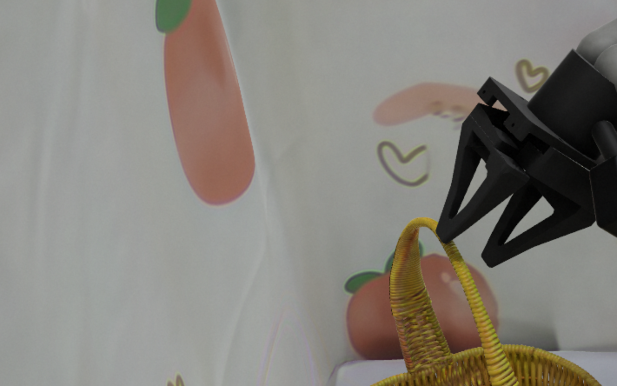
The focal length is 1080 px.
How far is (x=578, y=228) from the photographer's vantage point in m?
0.693

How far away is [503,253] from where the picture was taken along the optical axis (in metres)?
0.716

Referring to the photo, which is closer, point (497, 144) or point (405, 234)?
point (497, 144)

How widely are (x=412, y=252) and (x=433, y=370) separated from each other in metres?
0.127

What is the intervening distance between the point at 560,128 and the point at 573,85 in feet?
0.089

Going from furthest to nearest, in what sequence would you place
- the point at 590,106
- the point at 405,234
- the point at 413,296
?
the point at 413,296 → the point at 405,234 → the point at 590,106

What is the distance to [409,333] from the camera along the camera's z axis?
0.905 m

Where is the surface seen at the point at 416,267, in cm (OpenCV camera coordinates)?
(8.7, 6.0, 87.1)

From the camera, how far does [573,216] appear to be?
0.684 meters

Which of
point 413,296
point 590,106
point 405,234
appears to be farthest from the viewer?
point 413,296

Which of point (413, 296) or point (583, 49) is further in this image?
point (413, 296)

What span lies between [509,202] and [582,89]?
11.0cm

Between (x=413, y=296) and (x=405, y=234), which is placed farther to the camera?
(x=413, y=296)

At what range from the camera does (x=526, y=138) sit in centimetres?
70.1

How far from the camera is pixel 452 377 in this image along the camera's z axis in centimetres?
93.4

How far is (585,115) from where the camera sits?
2.148 ft

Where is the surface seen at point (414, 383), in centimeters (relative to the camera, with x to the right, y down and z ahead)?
(9.1, 16.3, 92.5)

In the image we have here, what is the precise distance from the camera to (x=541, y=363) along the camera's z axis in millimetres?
923

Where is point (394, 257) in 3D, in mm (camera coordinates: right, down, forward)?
(69, 51, 858)

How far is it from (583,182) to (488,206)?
0.062 m

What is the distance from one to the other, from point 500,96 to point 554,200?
8.4 cm

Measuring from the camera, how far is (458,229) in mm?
691

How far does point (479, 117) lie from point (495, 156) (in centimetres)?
4.0
